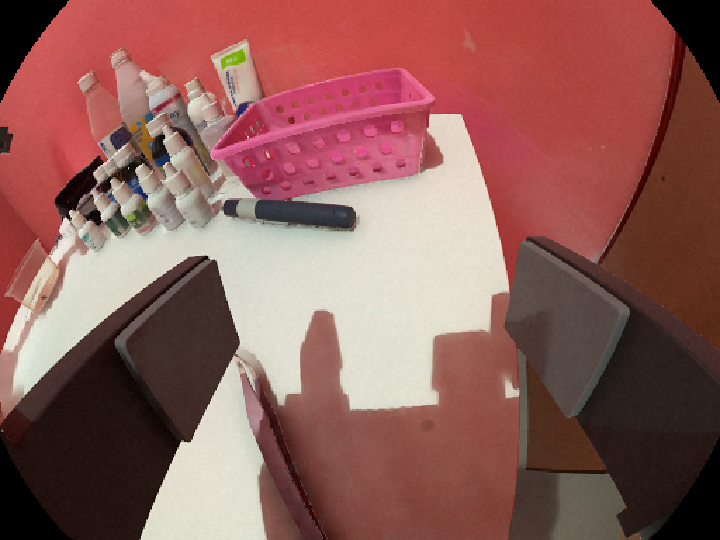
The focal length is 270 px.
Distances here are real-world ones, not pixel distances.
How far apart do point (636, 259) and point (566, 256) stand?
426mm

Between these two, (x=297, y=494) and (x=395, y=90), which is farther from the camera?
(x=395, y=90)

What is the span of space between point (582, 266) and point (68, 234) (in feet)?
2.59

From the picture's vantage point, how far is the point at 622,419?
2.6cm

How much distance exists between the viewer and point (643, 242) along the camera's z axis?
0.790 ft

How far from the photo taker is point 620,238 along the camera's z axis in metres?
0.30

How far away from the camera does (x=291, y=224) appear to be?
0.18 m

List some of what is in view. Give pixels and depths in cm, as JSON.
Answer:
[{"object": "white ointment tube", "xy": [248, 85], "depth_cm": 21.7}, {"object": "dropper bottle", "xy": [144, 215], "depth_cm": 22.0}, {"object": "dark pen-like cylinder", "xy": [345, 214], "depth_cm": 15.5}, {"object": "pink plastic basket", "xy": [342, 144], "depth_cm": 16.1}]

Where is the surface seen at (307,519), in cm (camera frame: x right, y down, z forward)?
(-2.0, 9.3, 7.0)

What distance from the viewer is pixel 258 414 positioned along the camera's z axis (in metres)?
0.09

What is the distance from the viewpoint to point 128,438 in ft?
0.09

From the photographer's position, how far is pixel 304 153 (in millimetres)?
165

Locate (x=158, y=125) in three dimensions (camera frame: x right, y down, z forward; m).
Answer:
(-0.208, -0.149, 0.200)

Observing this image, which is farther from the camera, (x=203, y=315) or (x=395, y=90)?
(x=395, y=90)

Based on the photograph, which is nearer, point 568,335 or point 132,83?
point 568,335

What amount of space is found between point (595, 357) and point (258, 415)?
0.11 metres

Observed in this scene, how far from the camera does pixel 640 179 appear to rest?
243 mm

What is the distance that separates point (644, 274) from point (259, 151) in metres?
0.49
